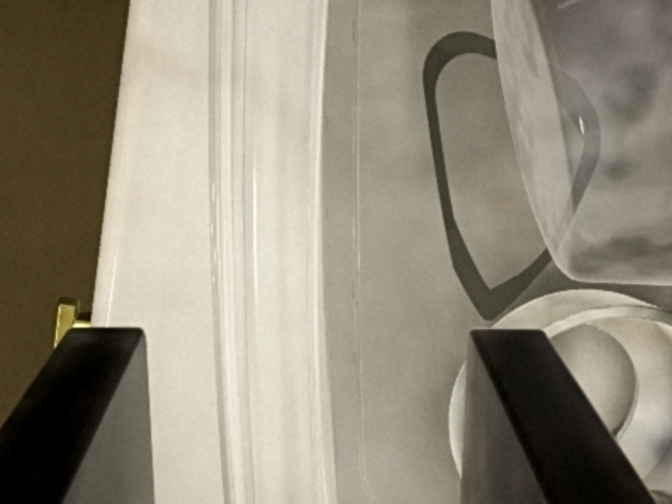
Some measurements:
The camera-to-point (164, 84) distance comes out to 16.1 cm.
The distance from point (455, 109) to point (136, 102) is 5.1 cm.
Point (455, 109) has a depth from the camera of 16.9 cm.
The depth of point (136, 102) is 16.1 cm.
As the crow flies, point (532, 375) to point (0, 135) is 59.7 cm.
